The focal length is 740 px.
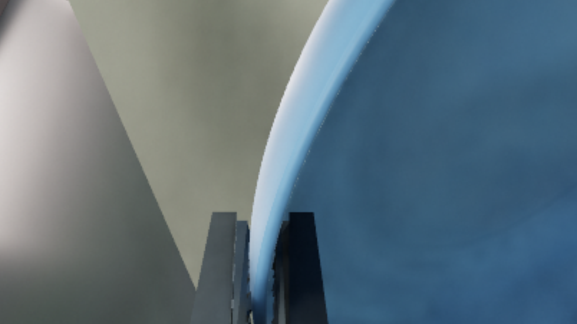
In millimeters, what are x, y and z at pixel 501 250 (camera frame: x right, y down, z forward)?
(63, 26, 219)

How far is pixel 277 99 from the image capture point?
0.498m

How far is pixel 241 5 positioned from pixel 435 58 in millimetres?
428

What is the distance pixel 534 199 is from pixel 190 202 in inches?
14.33

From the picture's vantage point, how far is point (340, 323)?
182mm

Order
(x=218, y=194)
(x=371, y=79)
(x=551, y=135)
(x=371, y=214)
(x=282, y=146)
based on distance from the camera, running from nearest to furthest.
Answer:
(x=282, y=146), (x=371, y=79), (x=371, y=214), (x=551, y=135), (x=218, y=194)

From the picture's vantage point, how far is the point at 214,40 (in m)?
0.571

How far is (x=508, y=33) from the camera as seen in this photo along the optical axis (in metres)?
0.150

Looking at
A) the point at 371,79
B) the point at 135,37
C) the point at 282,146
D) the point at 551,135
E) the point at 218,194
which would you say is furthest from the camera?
the point at 135,37

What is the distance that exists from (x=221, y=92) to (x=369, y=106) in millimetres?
413

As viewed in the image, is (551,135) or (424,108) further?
(551,135)

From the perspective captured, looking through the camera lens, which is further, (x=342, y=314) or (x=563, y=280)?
(x=563, y=280)

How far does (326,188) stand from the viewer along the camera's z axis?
0.494 feet

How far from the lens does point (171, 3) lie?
2.077ft

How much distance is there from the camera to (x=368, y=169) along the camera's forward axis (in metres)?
0.156

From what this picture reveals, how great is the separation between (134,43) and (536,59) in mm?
546

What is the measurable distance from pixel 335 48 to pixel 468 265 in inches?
5.30

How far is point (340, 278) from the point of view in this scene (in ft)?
0.577

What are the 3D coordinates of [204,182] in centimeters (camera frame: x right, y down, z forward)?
(-6.1, 1.5, 53.7)

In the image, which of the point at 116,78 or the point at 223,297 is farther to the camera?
the point at 116,78

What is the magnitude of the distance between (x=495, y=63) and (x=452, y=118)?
15mm

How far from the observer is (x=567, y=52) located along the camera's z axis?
0.167 meters

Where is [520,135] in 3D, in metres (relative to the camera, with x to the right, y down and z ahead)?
(0.057, -0.007, 0.181)
